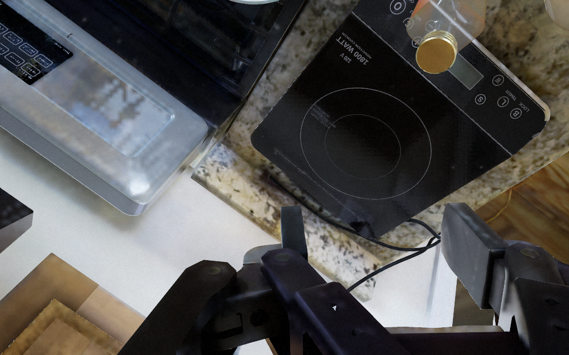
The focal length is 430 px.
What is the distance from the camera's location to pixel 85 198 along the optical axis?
67.8 centimetres

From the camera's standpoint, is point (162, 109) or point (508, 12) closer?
point (508, 12)

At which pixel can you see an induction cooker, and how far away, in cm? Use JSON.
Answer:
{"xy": [363, 84], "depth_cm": 59.4}

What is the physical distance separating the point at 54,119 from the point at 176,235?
0.866 feet

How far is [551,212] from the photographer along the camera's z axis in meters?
1.681

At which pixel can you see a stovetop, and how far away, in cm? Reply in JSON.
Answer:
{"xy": [245, 84], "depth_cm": 72.0}

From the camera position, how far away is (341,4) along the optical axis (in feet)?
1.981

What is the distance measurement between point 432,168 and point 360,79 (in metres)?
0.173

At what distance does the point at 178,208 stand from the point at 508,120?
1.746 feet

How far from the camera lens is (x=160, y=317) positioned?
0.095 metres

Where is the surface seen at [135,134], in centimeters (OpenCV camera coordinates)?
(-21.0, -6.1, 60.3)

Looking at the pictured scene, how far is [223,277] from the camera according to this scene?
11.0 cm

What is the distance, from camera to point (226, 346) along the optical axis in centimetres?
11.3

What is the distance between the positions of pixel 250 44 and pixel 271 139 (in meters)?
0.158

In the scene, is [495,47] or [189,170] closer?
[495,47]

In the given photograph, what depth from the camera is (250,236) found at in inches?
31.19

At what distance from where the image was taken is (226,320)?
0.111m

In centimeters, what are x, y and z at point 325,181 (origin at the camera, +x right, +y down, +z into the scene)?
(6.9, 0.6, 72.6)

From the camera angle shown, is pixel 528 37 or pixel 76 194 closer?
pixel 528 37
